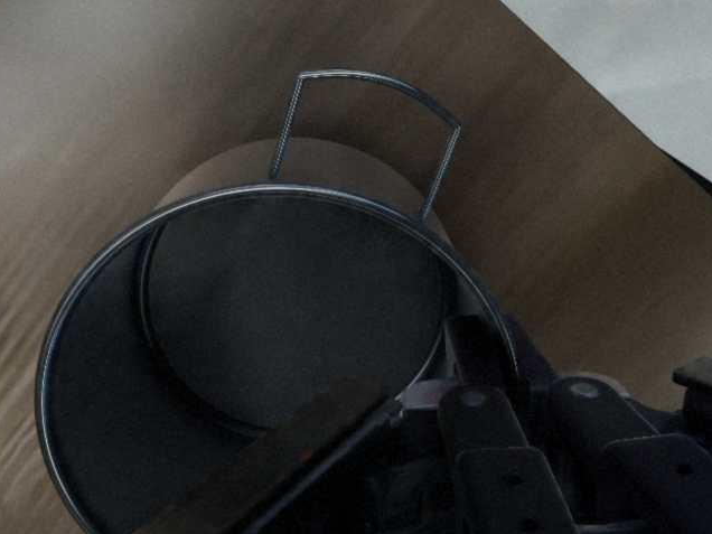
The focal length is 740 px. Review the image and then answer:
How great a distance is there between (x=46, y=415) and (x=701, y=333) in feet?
0.642

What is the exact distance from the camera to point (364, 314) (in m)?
0.208

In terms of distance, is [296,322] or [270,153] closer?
[270,153]

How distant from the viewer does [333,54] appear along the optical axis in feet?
0.682

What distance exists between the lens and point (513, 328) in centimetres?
15.7

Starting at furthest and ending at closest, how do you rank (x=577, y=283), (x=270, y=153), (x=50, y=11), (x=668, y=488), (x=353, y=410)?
1. (x=577, y=283)
2. (x=50, y=11)
3. (x=270, y=153)
4. (x=353, y=410)
5. (x=668, y=488)

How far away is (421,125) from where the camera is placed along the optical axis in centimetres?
21.5

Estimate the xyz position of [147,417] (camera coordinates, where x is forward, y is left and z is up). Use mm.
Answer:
(192, 54, -39)

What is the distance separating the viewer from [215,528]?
0.291ft

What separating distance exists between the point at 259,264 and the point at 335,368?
0.124 feet

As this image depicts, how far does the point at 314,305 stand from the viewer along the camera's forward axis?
0.677 feet

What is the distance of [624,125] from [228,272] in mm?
121

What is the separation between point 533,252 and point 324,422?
0.441 feet

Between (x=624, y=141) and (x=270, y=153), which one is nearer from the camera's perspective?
(x=270, y=153)

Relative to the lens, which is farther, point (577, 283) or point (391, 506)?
point (577, 283)

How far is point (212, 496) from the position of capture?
0.095 meters

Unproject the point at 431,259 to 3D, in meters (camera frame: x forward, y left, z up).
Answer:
(0.203, -0.021, 0.002)

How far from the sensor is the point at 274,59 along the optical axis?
0.208 metres

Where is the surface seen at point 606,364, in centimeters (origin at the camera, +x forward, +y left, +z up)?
(24.1, -8.1, -3.1)

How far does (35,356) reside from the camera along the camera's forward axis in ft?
0.762

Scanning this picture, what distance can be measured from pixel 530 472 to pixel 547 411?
3.2cm

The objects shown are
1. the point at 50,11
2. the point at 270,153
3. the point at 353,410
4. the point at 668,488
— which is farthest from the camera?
the point at 50,11

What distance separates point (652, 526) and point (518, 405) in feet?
0.165
